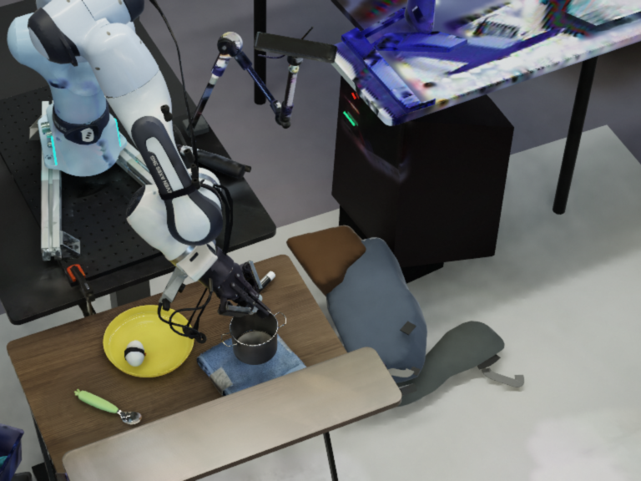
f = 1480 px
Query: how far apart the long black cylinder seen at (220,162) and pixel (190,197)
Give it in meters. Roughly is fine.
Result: 0.6 meters.
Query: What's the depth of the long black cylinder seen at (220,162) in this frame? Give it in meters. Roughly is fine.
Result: 3.3 meters.
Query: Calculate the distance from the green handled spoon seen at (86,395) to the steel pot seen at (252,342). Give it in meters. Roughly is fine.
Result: 0.3 meters.
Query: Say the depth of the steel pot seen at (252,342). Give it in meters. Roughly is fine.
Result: 2.9 meters.
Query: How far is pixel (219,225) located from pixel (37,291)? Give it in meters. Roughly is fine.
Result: 0.6 meters.
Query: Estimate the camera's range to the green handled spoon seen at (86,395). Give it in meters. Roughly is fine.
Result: 2.9 meters.
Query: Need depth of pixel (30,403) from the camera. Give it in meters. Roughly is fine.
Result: 2.9 meters.
